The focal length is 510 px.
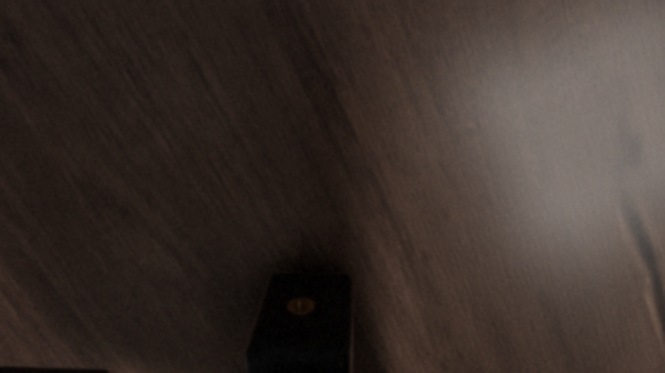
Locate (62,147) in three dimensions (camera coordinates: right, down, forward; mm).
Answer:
(-72, -11, 139)

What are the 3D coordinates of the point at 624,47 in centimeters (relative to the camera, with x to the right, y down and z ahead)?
(7.0, -3.4, 11.8)

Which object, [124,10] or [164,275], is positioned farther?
[164,275]

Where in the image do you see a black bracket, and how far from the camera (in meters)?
[310,330], 0.122 meters

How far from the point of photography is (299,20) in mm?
121

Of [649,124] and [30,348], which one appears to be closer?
[649,124]

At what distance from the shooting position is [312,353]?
11.6cm

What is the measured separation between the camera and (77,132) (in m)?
0.14

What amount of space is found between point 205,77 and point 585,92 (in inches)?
3.76

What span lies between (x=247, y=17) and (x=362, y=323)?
0.307ft

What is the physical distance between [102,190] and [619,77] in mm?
139

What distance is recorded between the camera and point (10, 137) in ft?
0.45

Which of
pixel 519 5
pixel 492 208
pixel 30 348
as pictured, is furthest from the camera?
pixel 30 348

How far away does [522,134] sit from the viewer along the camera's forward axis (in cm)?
12.9

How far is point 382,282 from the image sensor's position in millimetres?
149

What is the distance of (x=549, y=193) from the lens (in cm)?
13.4

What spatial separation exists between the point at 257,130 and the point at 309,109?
0.049ft

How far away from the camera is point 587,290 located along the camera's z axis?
0.14 meters
